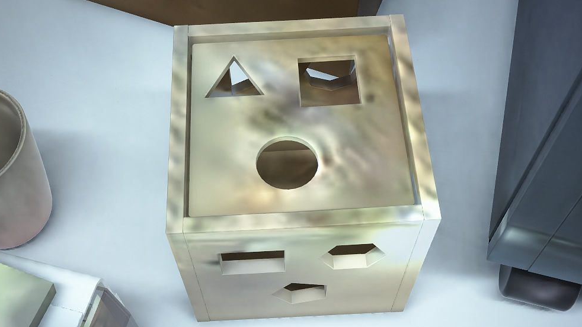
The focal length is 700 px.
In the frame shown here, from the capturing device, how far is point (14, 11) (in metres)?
0.623

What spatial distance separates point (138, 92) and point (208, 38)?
0.555 ft

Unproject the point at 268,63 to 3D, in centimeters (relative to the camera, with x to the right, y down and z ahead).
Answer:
(-1.4, -6.0, 41.9)

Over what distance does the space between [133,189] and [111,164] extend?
29 millimetres

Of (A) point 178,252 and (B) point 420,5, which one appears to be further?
(B) point 420,5

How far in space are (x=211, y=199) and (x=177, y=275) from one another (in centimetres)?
14.2

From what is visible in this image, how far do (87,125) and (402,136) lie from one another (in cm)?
28.3

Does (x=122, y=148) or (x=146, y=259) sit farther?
(x=122, y=148)

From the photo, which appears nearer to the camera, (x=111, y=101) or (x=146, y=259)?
(x=146, y=259)

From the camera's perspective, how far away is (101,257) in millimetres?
502

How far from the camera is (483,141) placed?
0.552 meters

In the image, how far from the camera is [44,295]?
329 millimetres

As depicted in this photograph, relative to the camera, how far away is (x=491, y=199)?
52.6 centimetres

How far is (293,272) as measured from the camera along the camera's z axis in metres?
0.411

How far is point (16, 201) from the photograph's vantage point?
0.450m

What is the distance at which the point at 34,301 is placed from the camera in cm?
32.7

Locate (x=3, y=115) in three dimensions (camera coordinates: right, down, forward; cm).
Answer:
(-19.3, -3.3, 47.0)

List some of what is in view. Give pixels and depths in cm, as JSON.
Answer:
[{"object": "wooden shape sorter", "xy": [360, 134], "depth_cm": 39.2}]
